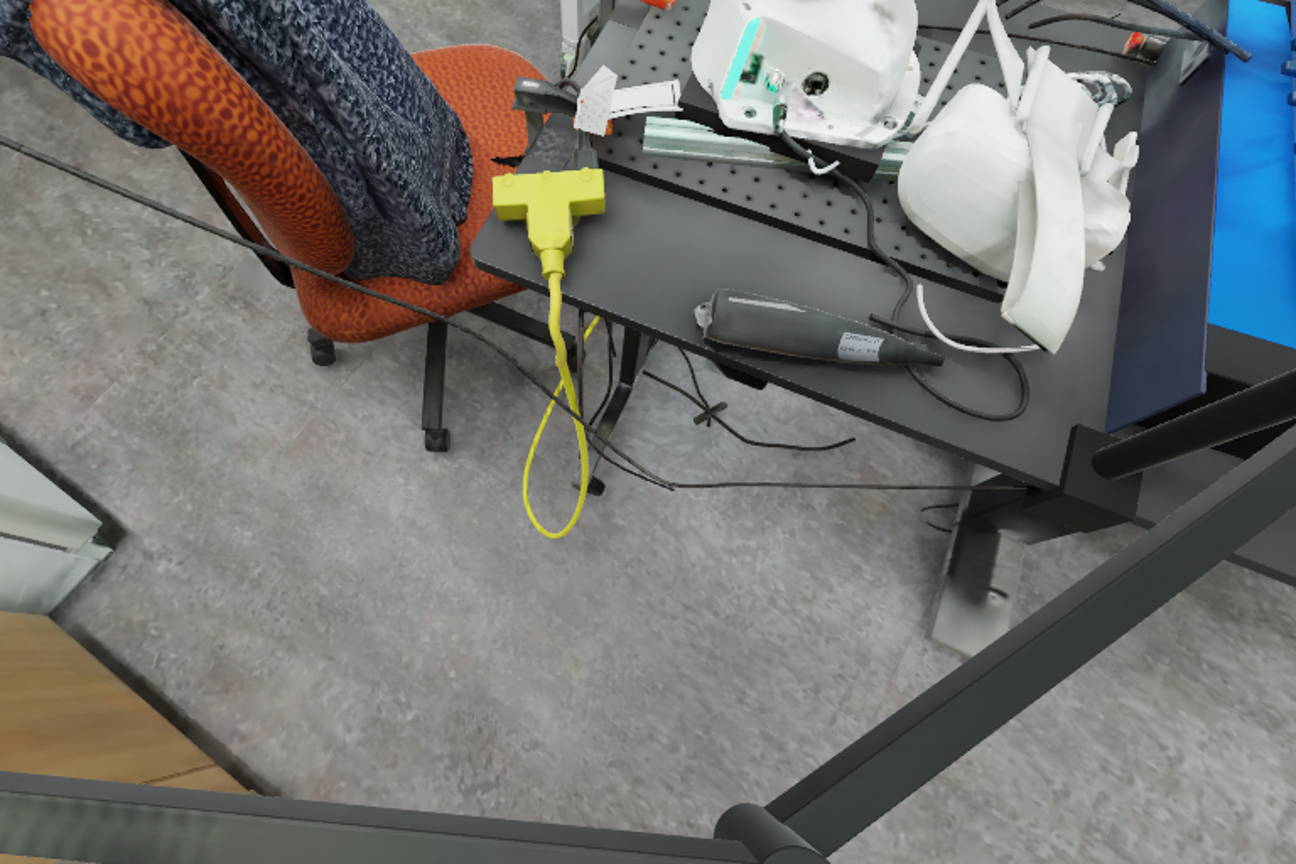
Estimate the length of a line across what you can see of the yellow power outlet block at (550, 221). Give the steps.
Real size ≈ 10.3 cm
Edge pixels: (546, 170), (555, 273)
Size in pixels = √((555 - 546)² + (273 - 170)²) = 103 px
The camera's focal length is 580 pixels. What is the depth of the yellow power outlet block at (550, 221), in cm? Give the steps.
Distance from the camera = focal length · real size / size in pixels = 580 · 10.3 / 103 = 58.0 cm
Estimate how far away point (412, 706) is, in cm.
115.8
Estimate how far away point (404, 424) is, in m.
1.348
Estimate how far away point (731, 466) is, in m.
1.315
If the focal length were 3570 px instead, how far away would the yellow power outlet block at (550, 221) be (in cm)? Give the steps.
Distance from the camera = focal length · real size / size in pixels = 3570 · 10.3 / 103 = 357.0 cm
